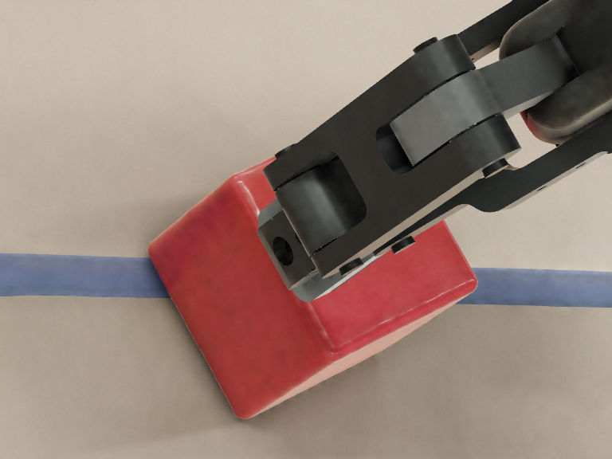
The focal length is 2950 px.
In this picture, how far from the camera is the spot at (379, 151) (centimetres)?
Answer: 54.7 cm
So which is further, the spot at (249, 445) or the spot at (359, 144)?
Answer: the spot at (249, 445)
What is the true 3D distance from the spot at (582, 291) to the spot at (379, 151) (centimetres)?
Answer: 23.8 cm
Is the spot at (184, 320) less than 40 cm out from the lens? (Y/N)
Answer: N
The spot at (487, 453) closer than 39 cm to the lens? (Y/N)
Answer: N
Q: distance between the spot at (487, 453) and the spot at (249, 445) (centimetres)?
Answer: 6.8 cm
